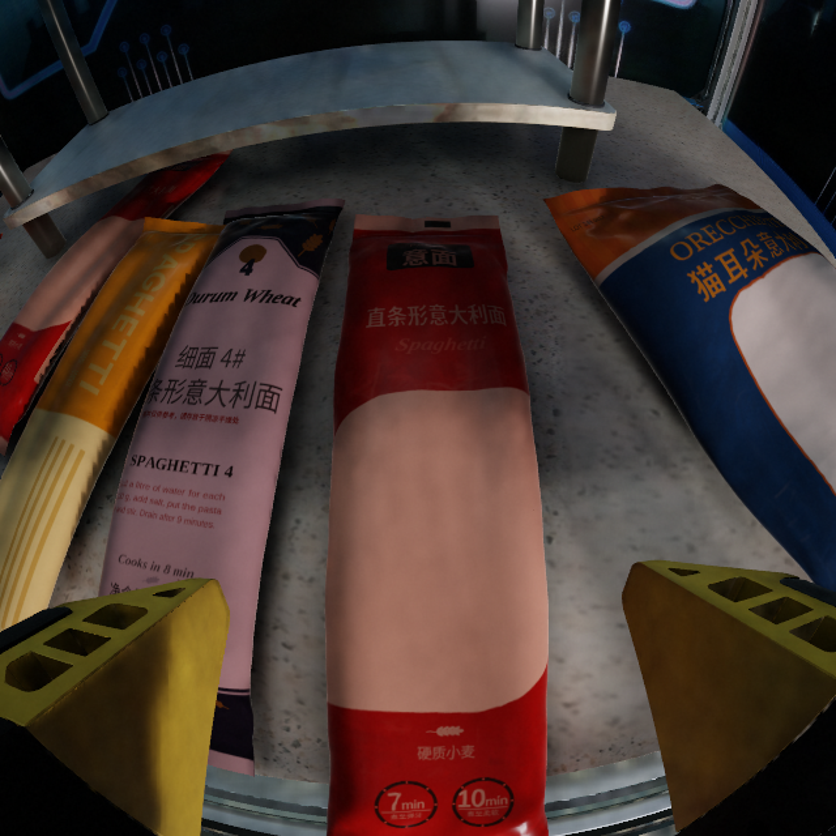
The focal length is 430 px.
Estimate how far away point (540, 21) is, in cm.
27.2
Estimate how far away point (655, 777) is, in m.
0.12
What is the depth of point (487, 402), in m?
0.16
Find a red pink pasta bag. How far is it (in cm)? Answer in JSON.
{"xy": [459, 436], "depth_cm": 15.6}
